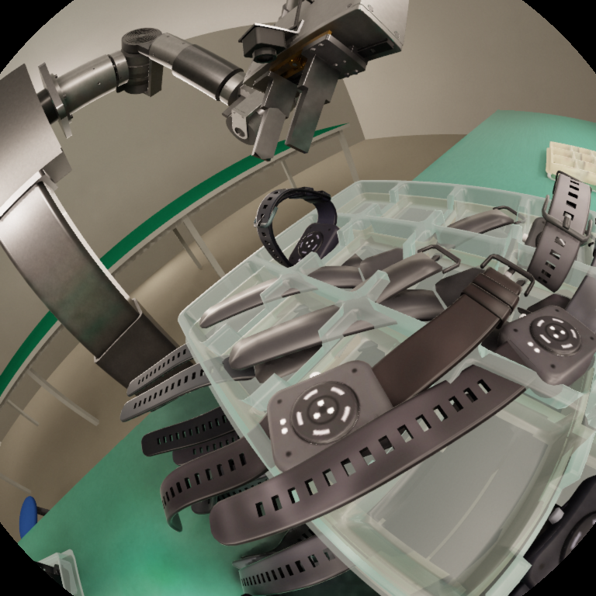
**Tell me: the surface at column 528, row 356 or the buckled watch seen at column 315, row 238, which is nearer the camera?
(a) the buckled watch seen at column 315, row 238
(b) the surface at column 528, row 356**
b

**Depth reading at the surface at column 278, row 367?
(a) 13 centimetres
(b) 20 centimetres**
a

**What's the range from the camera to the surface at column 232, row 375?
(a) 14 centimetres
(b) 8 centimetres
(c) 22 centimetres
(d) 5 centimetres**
a

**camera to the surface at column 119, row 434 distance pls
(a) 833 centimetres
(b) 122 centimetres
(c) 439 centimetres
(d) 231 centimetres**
b

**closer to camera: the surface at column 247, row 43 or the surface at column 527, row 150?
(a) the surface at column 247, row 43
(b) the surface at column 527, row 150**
a

